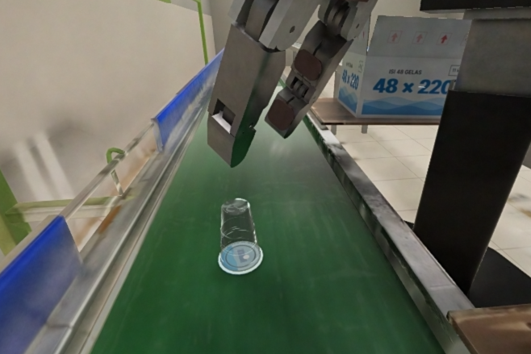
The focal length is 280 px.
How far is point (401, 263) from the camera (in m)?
0.354
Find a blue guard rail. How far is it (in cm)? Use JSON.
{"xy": [163, 118], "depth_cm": 66.3}
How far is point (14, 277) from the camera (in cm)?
23.7
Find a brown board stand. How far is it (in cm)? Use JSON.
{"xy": [324, 111], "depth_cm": 87.3}
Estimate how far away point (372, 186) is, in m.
0.502
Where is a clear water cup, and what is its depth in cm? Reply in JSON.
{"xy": [236, 259], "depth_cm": 36.3}
